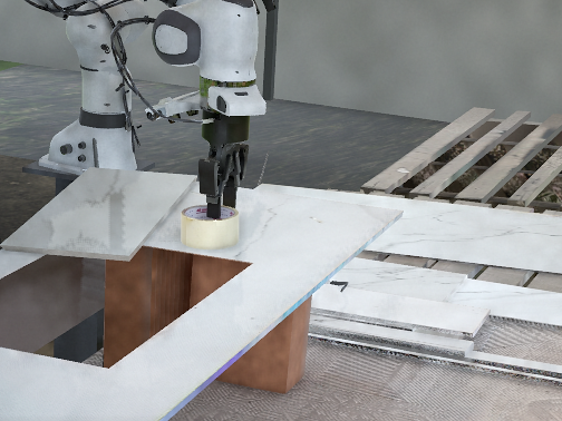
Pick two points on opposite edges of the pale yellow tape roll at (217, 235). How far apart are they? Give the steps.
Physical size ≈ 9.1 cm
Edges: (180, 227), (238, 227)
Size in the image = 238 - 180 = 58 px
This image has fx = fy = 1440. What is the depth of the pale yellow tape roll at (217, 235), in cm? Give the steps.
Depth = focal length * physical size / size in the image = 1440 * 9.1 / 58 = 225.9 cm
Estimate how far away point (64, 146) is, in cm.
326.1
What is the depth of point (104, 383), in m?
1.739
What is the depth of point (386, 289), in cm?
291.3
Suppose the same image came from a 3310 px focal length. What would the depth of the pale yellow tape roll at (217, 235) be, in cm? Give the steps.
Depth = focal length * physical size / size in the image = 3310 * 9.1 / 58 = 519.3 cm
